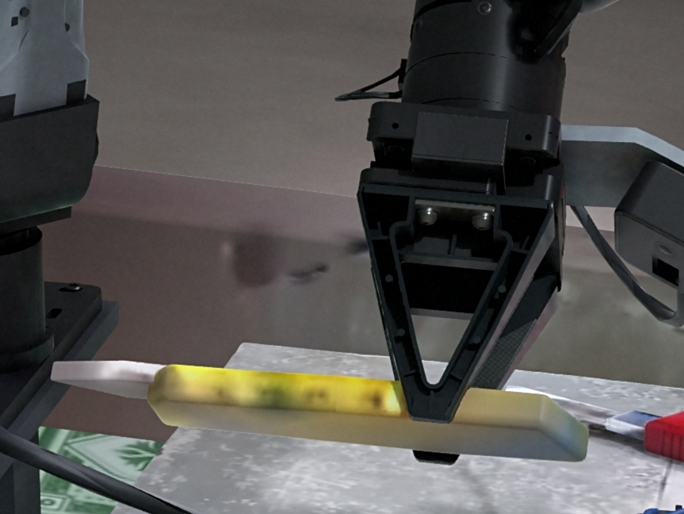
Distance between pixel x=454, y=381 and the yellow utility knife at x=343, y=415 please Measured point to point, pixel x=454, y=381 and the yellow utility knife at x=343, y=415 are 39 mm apart.
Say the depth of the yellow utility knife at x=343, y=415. The yellow utility knife at x=343, y=415 sits 946 mm from the camera.
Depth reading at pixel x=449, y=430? Pixel x=449, y=430 lies at roughly 947 mm from the camera.
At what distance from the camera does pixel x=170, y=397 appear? Pixel x=170, y=397 is at a depth of 954 mm.
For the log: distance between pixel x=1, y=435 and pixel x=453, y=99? The real-world distance between pixel x=1, y=435 and pixel x=453, y=99 is approximately 326 mm.
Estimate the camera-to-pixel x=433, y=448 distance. From the viewpoint of this photo, pixel x=433, y=448 is 966 mm away.
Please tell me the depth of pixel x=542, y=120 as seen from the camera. From the viewpoint of this photo, pixel x=542, y=120 is 943 mm away.
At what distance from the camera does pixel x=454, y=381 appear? Pixel x=454, y=381 sits 941 mm from the camera.
